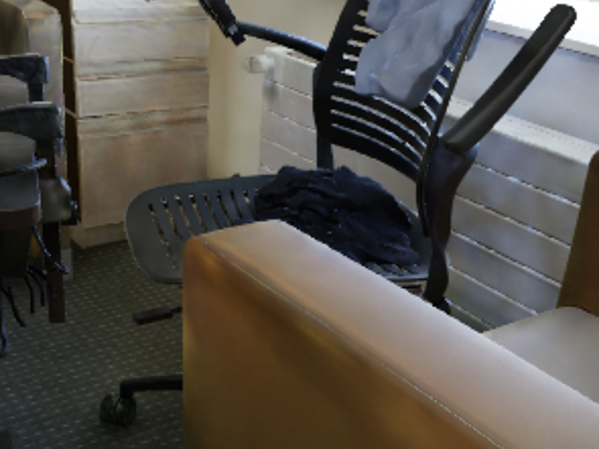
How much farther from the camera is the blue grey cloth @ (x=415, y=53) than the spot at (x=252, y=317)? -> 0.51 m
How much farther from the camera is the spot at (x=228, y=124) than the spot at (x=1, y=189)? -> 1.81 m
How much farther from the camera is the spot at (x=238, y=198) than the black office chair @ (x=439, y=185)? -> 0.39 m
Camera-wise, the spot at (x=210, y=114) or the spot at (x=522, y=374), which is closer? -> the spot at (x=522, y=374)
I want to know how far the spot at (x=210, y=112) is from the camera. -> 2.66 m
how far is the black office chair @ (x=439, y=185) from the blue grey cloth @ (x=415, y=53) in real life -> 0.23 m
